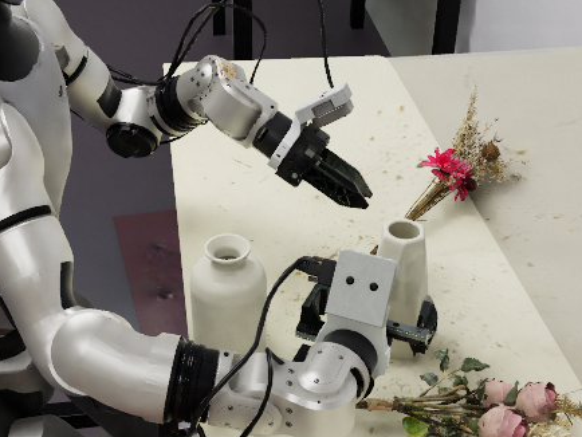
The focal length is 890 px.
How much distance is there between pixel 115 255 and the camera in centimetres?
235.8

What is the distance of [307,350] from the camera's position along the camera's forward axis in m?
0.745

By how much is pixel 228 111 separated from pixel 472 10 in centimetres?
168.3

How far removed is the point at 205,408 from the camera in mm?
682

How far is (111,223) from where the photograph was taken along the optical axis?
2479 millimetres

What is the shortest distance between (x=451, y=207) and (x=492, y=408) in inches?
15.93

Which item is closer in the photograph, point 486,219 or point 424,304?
point 424,304

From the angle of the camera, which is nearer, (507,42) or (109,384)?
(109,384)

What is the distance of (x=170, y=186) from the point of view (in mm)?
2635

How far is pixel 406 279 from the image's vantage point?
883 mm

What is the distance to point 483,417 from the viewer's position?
801 mm

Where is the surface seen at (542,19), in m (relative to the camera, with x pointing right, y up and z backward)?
(0.558, 0.443, -2.007)

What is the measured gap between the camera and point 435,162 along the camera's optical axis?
3.744 feet

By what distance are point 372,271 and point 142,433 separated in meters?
0.679

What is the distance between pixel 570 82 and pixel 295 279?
2.262 feet

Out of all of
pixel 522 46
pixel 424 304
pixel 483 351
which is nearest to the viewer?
pixel 424 304

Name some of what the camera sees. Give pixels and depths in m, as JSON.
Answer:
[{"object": "pink flower bouquet", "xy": [510, 408], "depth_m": 0.799}]

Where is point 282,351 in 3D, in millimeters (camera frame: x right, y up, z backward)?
(-9, -140, -941)
